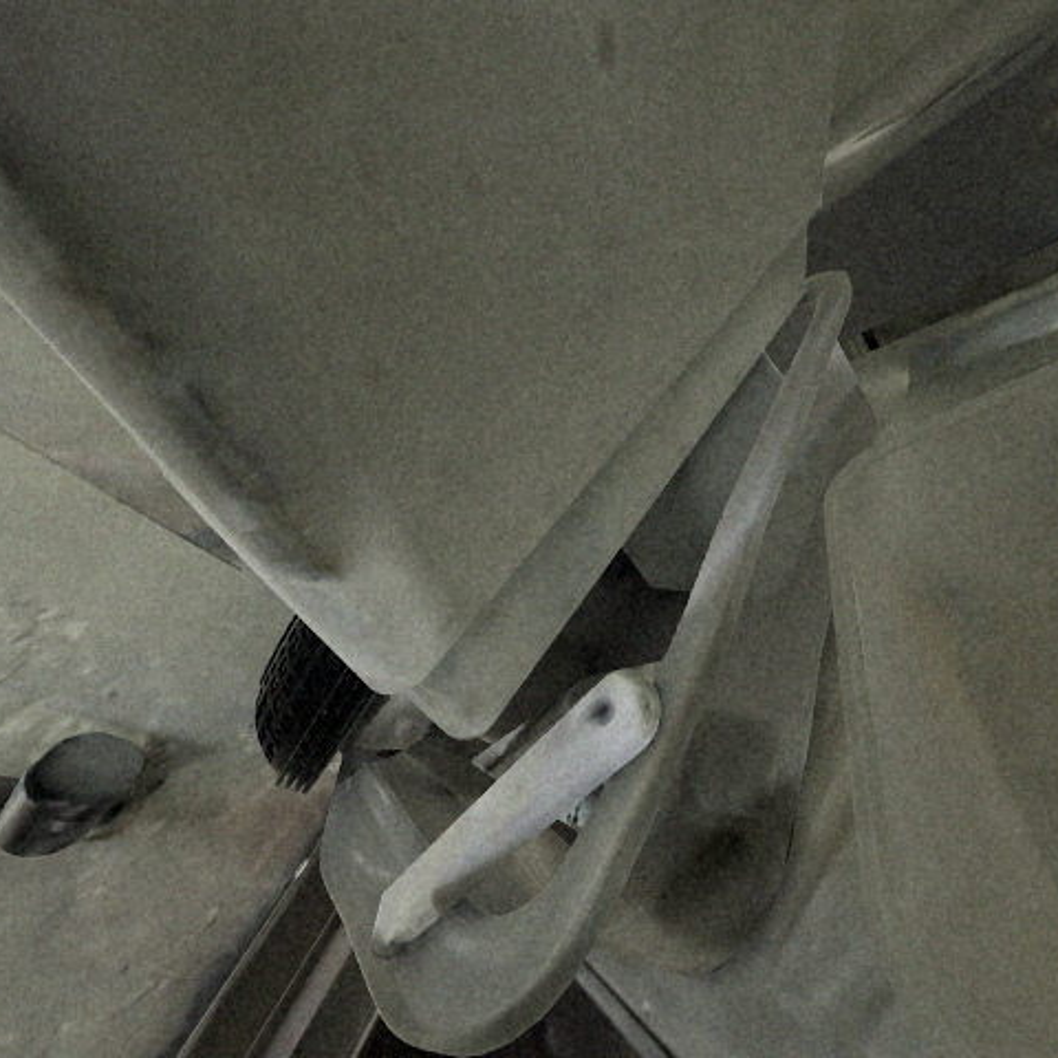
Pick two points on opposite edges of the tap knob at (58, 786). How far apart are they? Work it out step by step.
Physical size ≈ 4.3 cm
Edge pixels: (34, 762), (95, 823)
Apparent size = √((95 − 34)² + (823 − 762)²) = 86 px
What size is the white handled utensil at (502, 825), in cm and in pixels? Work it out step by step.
Physical size ≈ 10.8 cm
Edge pixels: (370, 950), (653, 685)
Apparent size = √((653 − 370)² + (950 − 685)²) = 388 px
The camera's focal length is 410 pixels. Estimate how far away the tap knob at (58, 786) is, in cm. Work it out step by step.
Distance = focal length × physical size ÷ apparent size = 410 × 4.3 ÷ 86 = 20.5 cm
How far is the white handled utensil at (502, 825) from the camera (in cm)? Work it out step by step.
Distance = focal length × physical size ÷ apparent size = 410 × 10.8 ÷ 388 = 11.4 cm
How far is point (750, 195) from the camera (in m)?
0.15
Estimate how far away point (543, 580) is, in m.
0.13
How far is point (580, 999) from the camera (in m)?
0.28
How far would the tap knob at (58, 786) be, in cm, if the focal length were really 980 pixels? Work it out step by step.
Distance = focal length × physical size ÷ apparent size = 980 × 4.3 ÷ 86 = 49.0 cm
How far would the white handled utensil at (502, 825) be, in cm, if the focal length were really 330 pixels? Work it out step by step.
Distance = focal length × physical size ÷ apparent size = 330 × 10.8 ÷ 388 = 9.2 cm
